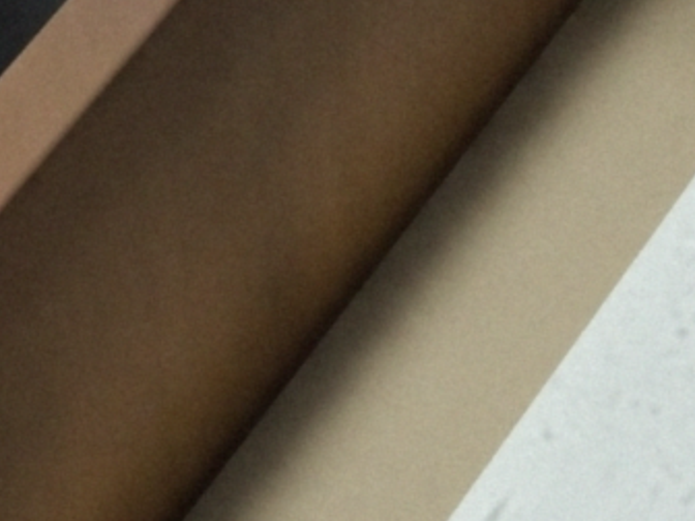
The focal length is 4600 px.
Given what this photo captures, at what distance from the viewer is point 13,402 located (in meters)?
0.817

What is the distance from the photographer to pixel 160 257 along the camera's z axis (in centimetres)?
85.0

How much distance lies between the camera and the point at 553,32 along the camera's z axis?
3.237 ft

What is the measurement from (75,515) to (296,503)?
58 millimetres

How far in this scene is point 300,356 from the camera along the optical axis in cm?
92.7

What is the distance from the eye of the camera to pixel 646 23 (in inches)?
38.72

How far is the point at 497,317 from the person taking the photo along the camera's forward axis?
92.9 centimetres

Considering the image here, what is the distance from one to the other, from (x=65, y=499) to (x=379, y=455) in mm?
80

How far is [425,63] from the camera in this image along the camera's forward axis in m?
0.930

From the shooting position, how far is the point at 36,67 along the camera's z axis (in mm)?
808

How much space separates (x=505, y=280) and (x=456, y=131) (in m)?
0.039

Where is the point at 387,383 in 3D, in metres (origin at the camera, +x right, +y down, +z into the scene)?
(0.008, 0.025, 0.919)

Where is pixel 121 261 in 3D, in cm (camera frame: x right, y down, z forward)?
(-4.1, 0.0, 83.6)

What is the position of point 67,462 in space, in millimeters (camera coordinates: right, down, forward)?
(-51, 37, 846)

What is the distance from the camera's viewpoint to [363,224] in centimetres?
93.1

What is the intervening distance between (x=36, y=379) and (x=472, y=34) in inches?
6.44

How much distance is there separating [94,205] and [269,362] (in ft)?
0.344
